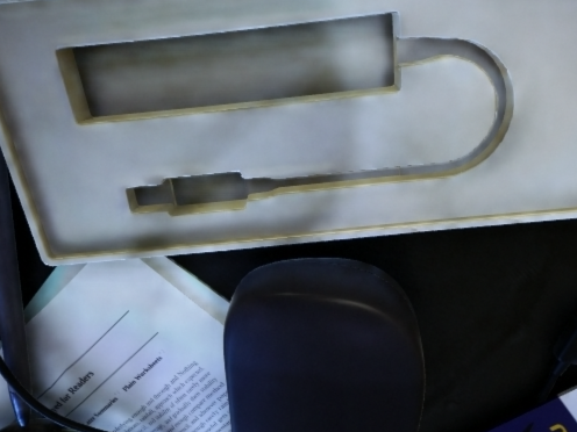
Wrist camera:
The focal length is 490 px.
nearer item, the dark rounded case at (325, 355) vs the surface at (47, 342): The dark rounded case at (325, 355)
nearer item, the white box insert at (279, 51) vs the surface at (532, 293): The white box insert at (279, 51)
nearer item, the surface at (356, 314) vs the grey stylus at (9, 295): The surface at (356, 314)
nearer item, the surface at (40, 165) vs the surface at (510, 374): The surface at (40, 165)
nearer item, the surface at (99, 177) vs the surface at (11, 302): The surface at (99, 177)
